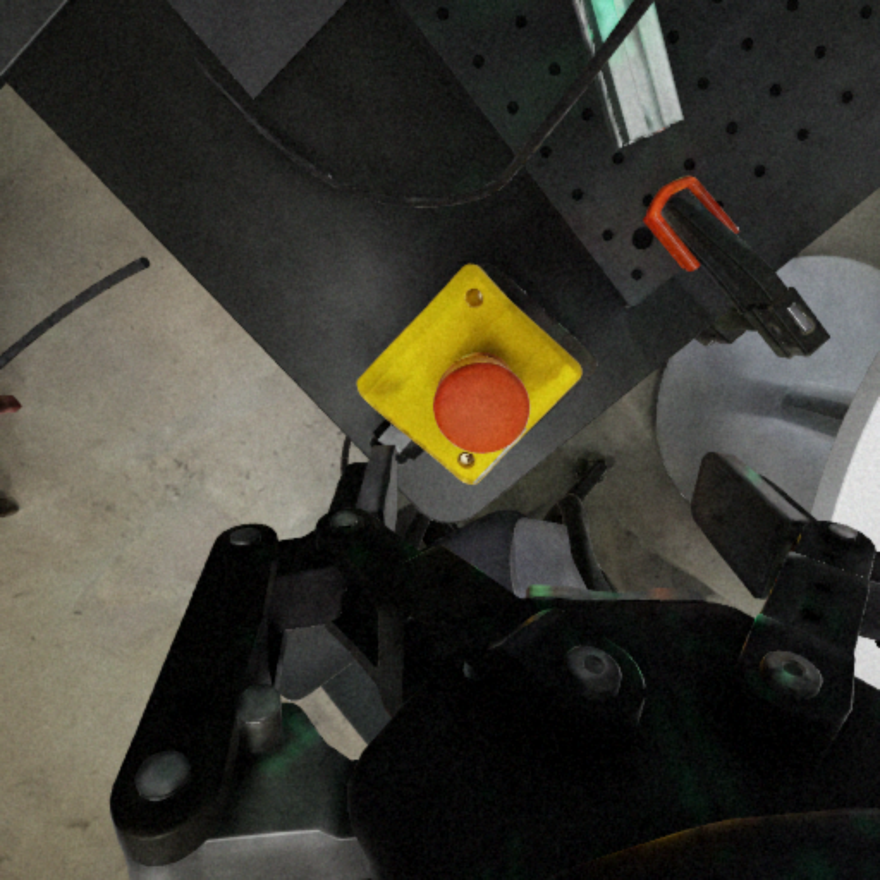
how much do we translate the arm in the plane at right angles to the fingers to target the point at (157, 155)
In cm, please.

Approximately 16.9cm to the left and 9.0cm up.

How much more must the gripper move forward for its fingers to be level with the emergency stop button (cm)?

Approximately 4.4cm.

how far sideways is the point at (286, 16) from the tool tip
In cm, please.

10.1cm to the left, approximately.

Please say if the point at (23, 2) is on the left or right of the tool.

Should be left.

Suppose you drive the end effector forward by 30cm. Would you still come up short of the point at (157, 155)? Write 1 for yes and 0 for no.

0

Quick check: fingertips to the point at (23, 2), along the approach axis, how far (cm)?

The point at (23, 2) is 16.1cm ahead.

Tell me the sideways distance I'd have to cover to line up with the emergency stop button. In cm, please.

I'd say 0.9cm to the left.

